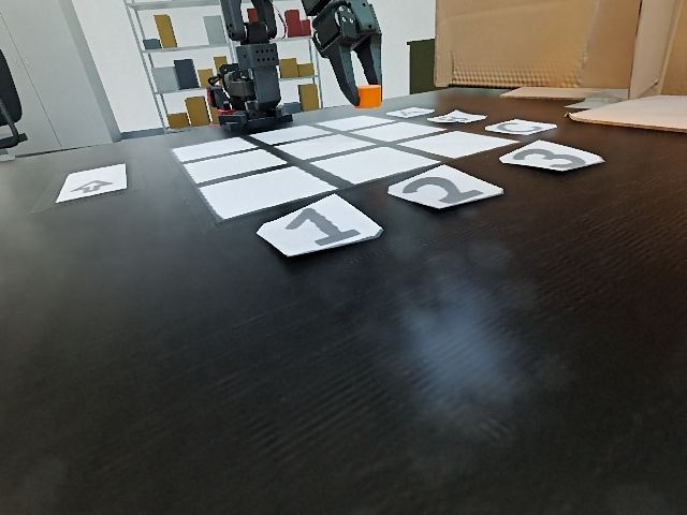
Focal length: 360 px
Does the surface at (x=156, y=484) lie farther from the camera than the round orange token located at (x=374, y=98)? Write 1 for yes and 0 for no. 0
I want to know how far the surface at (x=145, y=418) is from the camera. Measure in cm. About 10.7cm.
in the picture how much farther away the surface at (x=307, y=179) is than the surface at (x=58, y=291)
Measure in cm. About 12.2cm.
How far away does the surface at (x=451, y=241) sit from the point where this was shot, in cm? About 18.6cm.
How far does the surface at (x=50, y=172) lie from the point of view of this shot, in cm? About 40.6cm.
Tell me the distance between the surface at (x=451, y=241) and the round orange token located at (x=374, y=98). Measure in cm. About 25.6cm.
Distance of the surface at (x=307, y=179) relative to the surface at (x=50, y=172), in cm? About 31.8cm.
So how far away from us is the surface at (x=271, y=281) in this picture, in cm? About 16.7cm.
